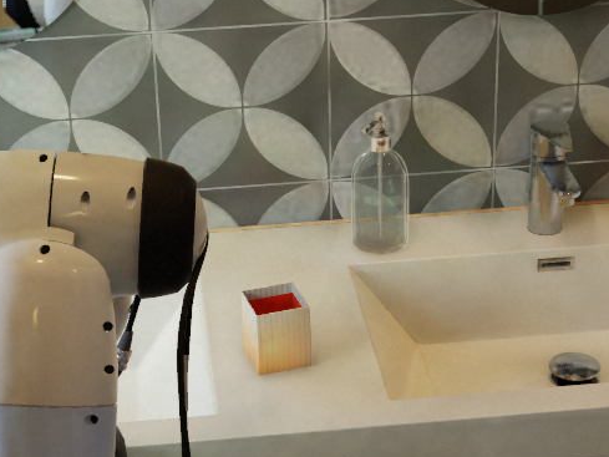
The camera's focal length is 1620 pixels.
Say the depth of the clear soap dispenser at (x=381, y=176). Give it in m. It's about 2.07 m away.
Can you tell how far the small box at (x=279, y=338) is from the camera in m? It's 1.84 m away.
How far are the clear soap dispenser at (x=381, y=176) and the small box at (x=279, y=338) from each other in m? Straight line: 0.32 m.
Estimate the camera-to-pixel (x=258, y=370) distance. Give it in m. Looks like 1.85 m.
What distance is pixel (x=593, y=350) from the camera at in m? Somewhere near 2.14 m.
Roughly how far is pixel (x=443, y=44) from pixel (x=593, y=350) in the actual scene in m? approx 0.45 m
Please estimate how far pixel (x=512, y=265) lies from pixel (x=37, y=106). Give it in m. roughly 0.65 m
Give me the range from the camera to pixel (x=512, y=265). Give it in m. It's about 2.13 m away.
